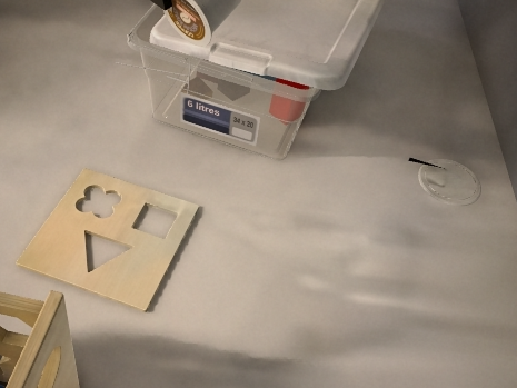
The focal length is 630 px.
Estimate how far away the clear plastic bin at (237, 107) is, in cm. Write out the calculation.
Actual size ≈ 17.7 cm
Edges: (141, 55), (295, 134)
Apparent size = sqrt((295 - 141)^2 + (134 - 55)^2) = 173 px
Distance = focal length * actual size / apparent size = 630 * 17.7 / 173 = 64.5 cm
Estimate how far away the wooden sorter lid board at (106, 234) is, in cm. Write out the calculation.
Actual size ≈ 12.8 cm
Edges: (50, 214), (173, 259)
Apparent size = sqrt((173 - 50)^2 + (259 - 214)^2) = 131 px
Distance = focal length * actual size / apparent size = 630 * 12.8 / 131 = 61.6 cm
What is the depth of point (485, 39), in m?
0.84
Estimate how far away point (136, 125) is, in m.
0.71
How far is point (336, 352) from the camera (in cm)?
54.8
